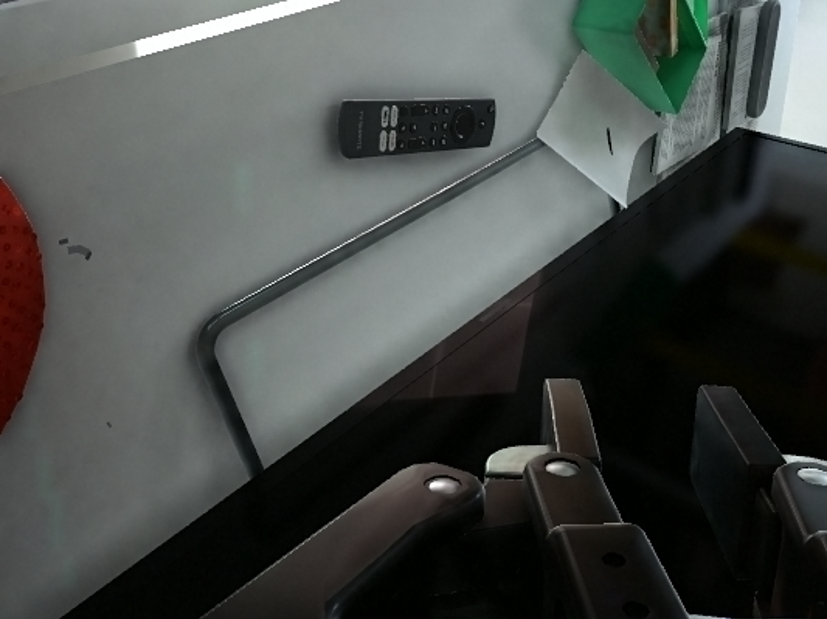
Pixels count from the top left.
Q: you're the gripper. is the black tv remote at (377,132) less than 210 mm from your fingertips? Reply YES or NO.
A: NO
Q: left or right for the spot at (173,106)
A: Left, judging by the image.
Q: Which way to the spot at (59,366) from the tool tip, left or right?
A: Left, I think.
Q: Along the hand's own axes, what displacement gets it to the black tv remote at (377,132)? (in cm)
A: Move the gripper 11.5 cm left, 2.7 cm up and 39.5 cm forward.
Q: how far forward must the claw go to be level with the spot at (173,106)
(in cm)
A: The spot at (173,106) is 29.2 cm ahead.
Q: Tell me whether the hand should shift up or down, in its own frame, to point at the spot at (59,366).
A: To aim directly at the spot at (59,366), the end effector must shift, in its own frame, down.
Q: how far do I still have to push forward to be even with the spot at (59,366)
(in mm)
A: 245 mm from the fingertips.
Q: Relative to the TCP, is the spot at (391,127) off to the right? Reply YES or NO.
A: NO
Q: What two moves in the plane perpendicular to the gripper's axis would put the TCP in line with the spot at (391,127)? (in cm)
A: To line the gripper up with the spot at (391,127) in its own frame, it should move 10.7 cm left and 2.9 cm up.
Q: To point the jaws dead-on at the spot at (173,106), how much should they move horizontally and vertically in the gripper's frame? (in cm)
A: To center the spot at (173,106) on the tool axis, the gripper moves 20.9 cm left and 5.0 cm up.
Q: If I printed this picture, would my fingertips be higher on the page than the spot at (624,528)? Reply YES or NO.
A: YES.
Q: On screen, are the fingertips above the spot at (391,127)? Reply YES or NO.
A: NO.
